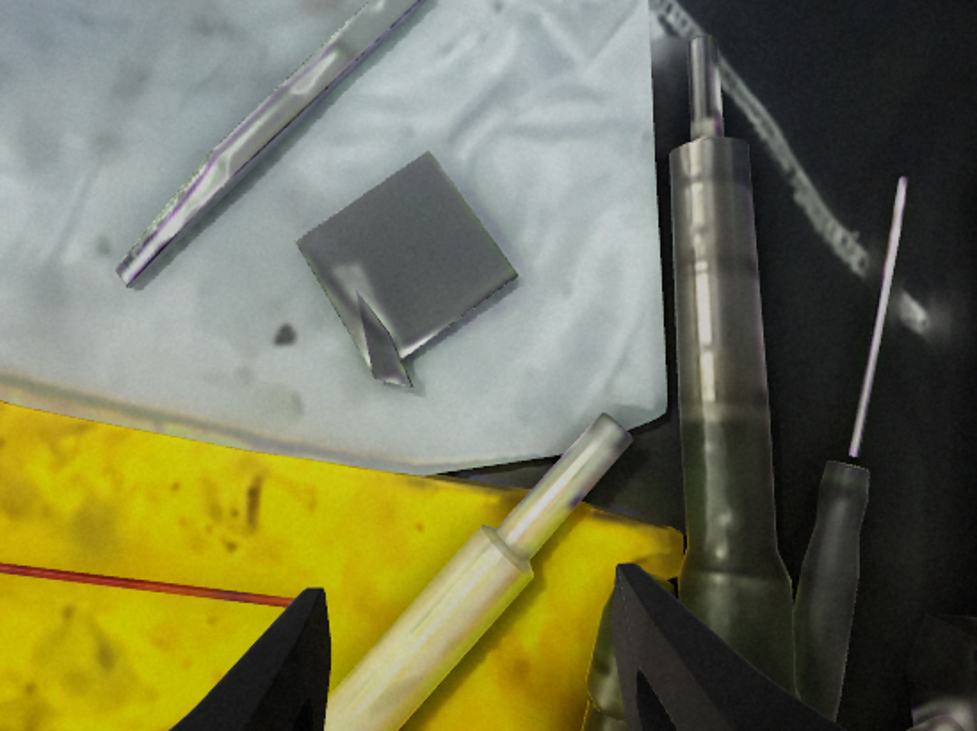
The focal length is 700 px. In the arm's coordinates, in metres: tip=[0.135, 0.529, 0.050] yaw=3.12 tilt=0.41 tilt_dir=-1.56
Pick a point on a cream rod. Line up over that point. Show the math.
Cream rod: at (411, 658)
Going straight down, the gripper lands at: (469, 501)
Error right in the picture ≈ -0.013 m
Error up in the picture ≈ -0.032 m
Picture right, in the arm's axes = (cos(yaw), sin(yaw)) = (cos(3.12), sin(3.12)) = (-1.000, 0.022)
Picture up, in the arm's axes = (-sin(yaw), cos(yaw)) = (-0.022, -1.000)
Move = error right × picture right + error up × picture up = -0.013 × (-1.000, 0.022) + (-0.032) × (-0.022, -1.000) = (0.014, 0.032) m
Goal = tip + move = (0.135, 0.529) + (0.014, 0.032) = (0.149, 0.561) m
Length of the move = √(0.014² + 0.032²) = 0.035 m
Lined up before moving (within 0.02 m)? 0.035 ≥ 0.02, so no
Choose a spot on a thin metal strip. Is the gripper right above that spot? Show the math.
Thin metal strip: at (335, 50)
Going straight down, the gripper lands at: (469, 501)
Error right in the picture ≈ -0.030 m
Error up in the picture ≈ 0.112 m
Picture right, in the arm's axes = (cos(yaw), sin(yaw)) = (cos(3.12), sin(3.12)) = (-1.000, 0.022)
Picture up, in the arm's axes = (-sin(yaw), cos(yaw)) = (-0.022, -1.000)
Move = error right × picture right + error up × picture up = -0.030 × (-1.000, 0.022) + 0.112 × (-0.022, -1.000) = (0.028, -0.113) m
Goal = tip + move = (0.135, 0.529) + (0.028, -0.113) = (0.163, 0.416) m
Length of the move = √(0.028² + (-0.113)²) = 0.116 m
Lined up (within 0.02 m)? 0.116 ≥ 0.02, so no
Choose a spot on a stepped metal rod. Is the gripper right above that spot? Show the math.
Stepped metal rod: at (732, 539)
Going straight down, the gripper lands at: (469, 501)
Error right in the picture ≈ 0.060 m
Error up in the picture ≈ -0.006 m
Picture right, in the arm's axes = (cos(yaw), sin(yaw)) = (cos(3.12), sin(3.12)) = (-1.000, 0.022)
Picture up, in the arm's axes = (-sin(yaw), cos(yaw)) = (-0.022, -1.000)
Move = error right × picture right + error up × picture up = 0.060 × (-1.000, 0.022) + (-0.006) × (-0.022, -1.000) = (-0.060, 0.007) m
Goal = tip + move = (0.135, 0.529) + (-0.060, 0.007) = (0.075, 0.536) m
Length of the move = √((-0.060)² + 0.007²) = 0.060 m
Lined up (within 0.02 m)? 0.060 ≥ 0.02, so no
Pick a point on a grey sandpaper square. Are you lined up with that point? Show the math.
Grey sandpaper square: at (388, 242)
Going straight down, the gripper lands at: (469, 501)
Error right in the picture ≈ -0.018 m
Error up in the picture ≈ 0.065 m
Picture right, in the arm's axes = (cos(yaw), sin(yaw)) = (cos(3.12), sin(3.12)) = (-1.000, 0.022)
Picture up, in the arm's axes = (-sin(yaw), cos(yaw)) = (-0.022, -1.000)
Move = error right × picture right + error up × picture up = -0.018 × (-1.000, 0.022) + 0.065 × (-0.022, -1.000) = (0.017, -0.065) m
Goal = tip + move = (0.135, 0.529) + (0.017, -0.065) = (0.152, 0.464) m
Length of the move = √(0.017² + (-0.065)²) = 0.067 m
Lined up (within 0.02 m)? 0.067 ≥ 0.02, so no
